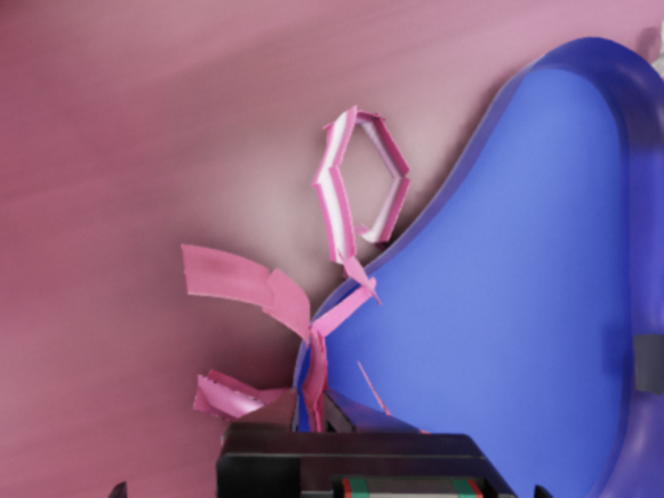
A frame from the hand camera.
How far from the camera would you say the pink ribbon located at (275, 288) is?
[a] 47 millimetres
[b] 81 millimetres
[c] 236 millimetres
[d] 138 millimetres
d

what is distance between the pink ribbon located at (275, 288) and the surface at (623, 123)
[a] 65 millimetres
[b] 216 millimetres
[c] 97 millimetres
[d] 145 millimetres
b

Estimate the camera's range to the surface at (663, 334).
[a] 45 millimetres
[b] 21 millimetres
[c] 96 millimetres
[d] 206 millimetres
d

Say whether the surface at (338, 235) is located less than 330 millimetres from the camera that shot this.
[a] Yes
[b] No
a

Length of the straight line joining the surface at (663, 334) and the surface at (447, 187)?
[a] 219 millimetres
[b] 57 millimetres
[c] 89 millimetres
[d] 140 millimetres
d

Guess how far the surface at (361, 415) is from the lens.
[a] 112 millimetres
[b] 58 millimetres
a

Which is more close to camera, the surface at (635, 412) or the surface at (447, 187)?
[a] the surface at (635, 412)
[b] the surface at (447, 187)
b

